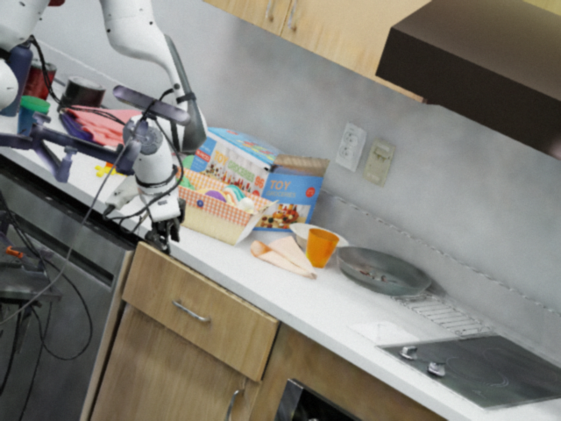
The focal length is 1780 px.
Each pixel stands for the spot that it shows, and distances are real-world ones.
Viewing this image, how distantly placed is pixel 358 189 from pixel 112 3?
3.374ft

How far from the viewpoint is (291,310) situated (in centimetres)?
398.2

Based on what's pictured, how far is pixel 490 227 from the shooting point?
4382 mm

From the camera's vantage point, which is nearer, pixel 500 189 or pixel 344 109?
pixel 500 189

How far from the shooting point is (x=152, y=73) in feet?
16.699

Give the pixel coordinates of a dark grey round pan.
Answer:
(396, 268)

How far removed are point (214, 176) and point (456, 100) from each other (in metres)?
1.033

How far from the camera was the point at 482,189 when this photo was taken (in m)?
4.395

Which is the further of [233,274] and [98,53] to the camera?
[98,53]

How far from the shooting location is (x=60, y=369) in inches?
173.63

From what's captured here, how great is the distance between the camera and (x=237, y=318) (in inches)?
159.73

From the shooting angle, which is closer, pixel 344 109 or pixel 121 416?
pixel 121 416

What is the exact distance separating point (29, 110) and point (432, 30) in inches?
50.85

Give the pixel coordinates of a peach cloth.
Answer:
(287, 254)

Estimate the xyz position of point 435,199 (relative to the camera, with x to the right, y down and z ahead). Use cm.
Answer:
(39.0, -2.8, 448.4)

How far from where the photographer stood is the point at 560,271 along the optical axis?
13.976 feet

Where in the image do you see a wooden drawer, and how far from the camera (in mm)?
[195,296], 4136 mm

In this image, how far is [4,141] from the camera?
12.105ft

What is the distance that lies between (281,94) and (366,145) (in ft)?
1.039

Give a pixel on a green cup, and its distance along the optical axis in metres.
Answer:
(41, 104), 4.708 metres

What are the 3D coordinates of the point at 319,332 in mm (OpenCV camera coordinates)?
(86, 270, 3917)
